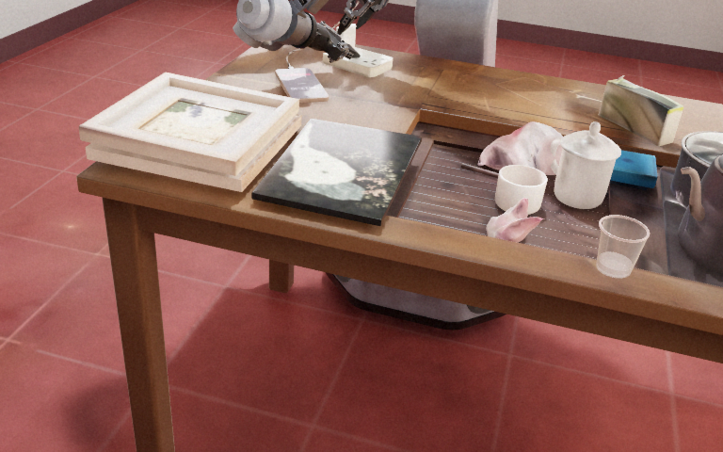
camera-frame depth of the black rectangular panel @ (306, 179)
1.11m
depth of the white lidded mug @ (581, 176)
1.17m
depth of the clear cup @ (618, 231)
0.99m
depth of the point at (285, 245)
1.10m
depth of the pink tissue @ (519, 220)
1.06m
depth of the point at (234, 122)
1.20m
